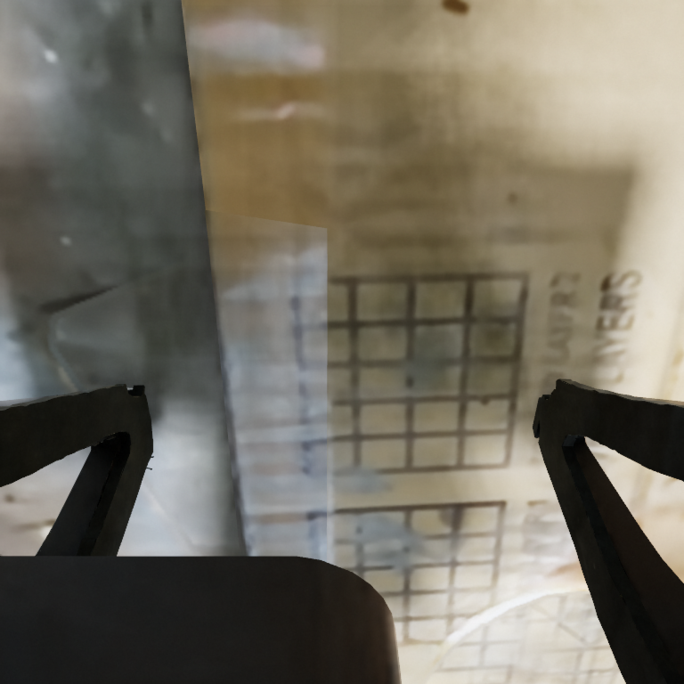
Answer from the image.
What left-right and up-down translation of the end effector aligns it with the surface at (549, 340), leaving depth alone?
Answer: right 1.9 inches; up 0.5 inches
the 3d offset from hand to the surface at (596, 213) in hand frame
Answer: right 2.1 inches; up 1.7 inches; forward 0.4 inches
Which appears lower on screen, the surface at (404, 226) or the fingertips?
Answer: the fingertips
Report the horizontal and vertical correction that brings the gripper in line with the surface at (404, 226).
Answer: right 0.5 inches; up 1.6 inches
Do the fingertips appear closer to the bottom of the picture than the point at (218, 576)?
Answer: no
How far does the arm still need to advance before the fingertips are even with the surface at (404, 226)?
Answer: 0.4 inches
